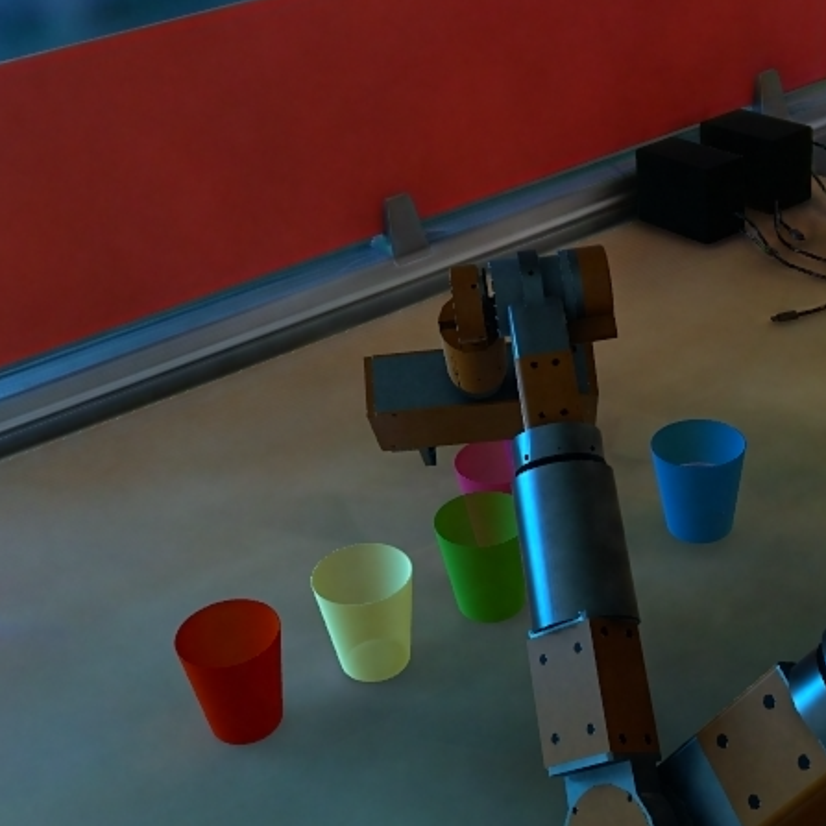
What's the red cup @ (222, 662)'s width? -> 0.066m
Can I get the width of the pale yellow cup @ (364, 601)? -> 0.067m
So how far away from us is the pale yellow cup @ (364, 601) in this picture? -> 1.047m
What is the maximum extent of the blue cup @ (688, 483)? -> 0.103m
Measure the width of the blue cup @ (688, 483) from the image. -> 0.064m
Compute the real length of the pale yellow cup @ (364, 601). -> 0.102m
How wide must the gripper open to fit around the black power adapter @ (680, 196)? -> 0.137m
